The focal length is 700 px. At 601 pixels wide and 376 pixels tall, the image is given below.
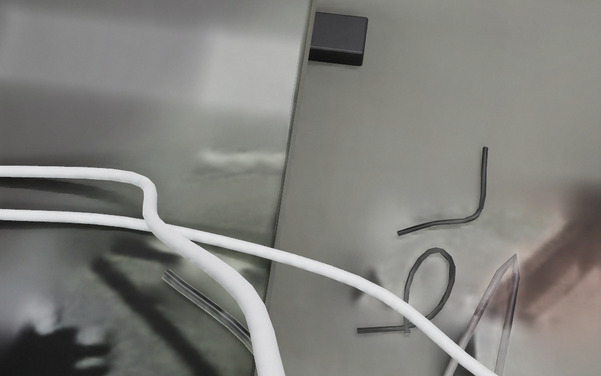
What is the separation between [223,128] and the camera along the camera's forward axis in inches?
10.30

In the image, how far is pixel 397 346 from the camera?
1024 millimetres

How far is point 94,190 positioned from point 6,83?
5.7 centimetres

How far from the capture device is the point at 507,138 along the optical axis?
111.7 cm

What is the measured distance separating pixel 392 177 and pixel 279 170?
0.86 meters

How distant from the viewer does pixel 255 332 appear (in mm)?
112

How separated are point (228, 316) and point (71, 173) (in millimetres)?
75

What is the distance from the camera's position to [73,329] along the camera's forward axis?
0.793 feet

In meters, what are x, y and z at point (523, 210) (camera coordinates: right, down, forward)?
(0.346, 0.034, 1.081)

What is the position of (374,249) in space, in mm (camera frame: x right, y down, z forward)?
(113, 95, 1068)

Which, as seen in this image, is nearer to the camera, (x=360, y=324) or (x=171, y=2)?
(x=171, y=2)

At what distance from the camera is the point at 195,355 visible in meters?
0.24

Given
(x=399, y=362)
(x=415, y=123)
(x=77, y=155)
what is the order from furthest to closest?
(x=415, y=123)
(x=399, y=362)
(x=77, y=155)

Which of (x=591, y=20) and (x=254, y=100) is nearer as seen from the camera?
(x=254, y=100)

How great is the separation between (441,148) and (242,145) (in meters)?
0.89

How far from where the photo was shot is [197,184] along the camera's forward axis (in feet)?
0.84

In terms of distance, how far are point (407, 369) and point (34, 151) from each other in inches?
33.14

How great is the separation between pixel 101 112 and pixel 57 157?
0.02 metres

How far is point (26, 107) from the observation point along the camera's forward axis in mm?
266

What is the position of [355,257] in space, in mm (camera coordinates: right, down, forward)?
(84, 106, 1065)

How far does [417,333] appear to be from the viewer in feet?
3.38

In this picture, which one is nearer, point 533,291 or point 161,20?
point 161,20

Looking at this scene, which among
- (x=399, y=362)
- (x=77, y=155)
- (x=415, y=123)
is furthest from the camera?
(x=415, y=123)
